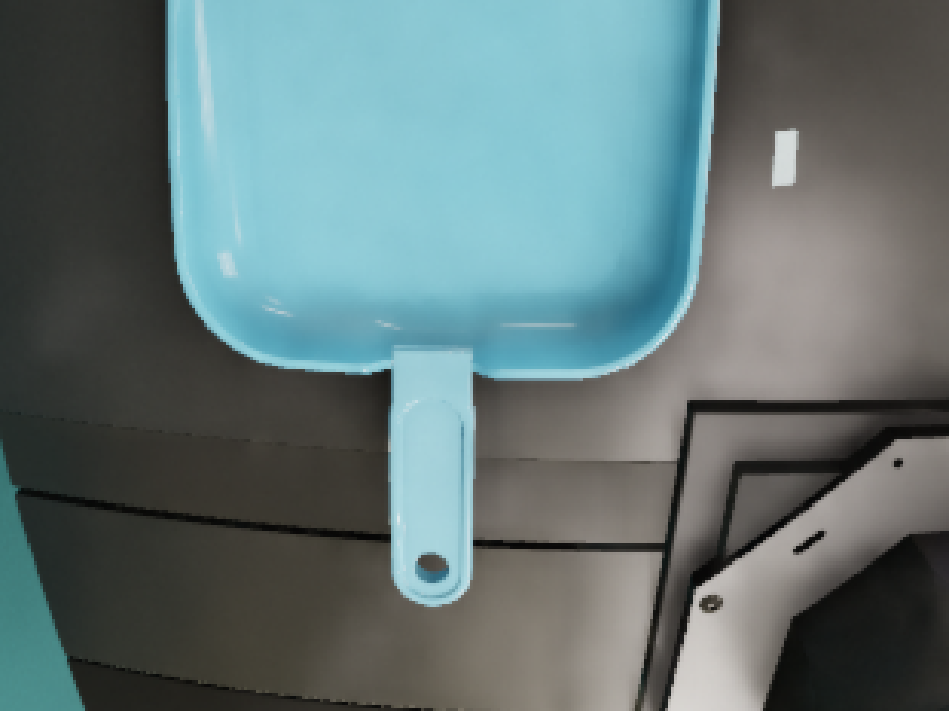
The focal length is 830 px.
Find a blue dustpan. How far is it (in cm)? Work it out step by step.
Pixel: (544, 80)
Opposite edges: (177, 263), (698, 263)
Size in pixels = 698 - 177 = 521 px
Physical size ≈ 14.6 cm
Distance = focal length × physical size / size in pixels = 830 × 14.6 / 521 = 23.3 cm
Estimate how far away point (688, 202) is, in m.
0.219
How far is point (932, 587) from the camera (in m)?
0.231
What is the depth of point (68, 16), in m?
0.226
